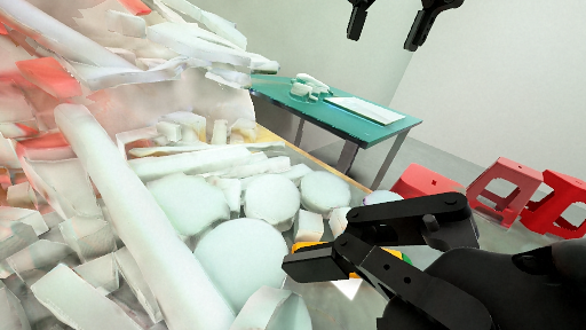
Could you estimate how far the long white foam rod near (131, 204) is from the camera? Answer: Roughly 158 millimeters
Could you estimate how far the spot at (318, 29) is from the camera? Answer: Roughly 1393 millimeters
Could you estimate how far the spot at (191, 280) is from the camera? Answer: Roughly 134 millimeters
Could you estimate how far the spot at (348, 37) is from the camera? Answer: Roughly 304 millimeters
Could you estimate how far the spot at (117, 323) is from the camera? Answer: Roughly 127 millimeters
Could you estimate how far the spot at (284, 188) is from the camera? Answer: Roughly 286 millimeters
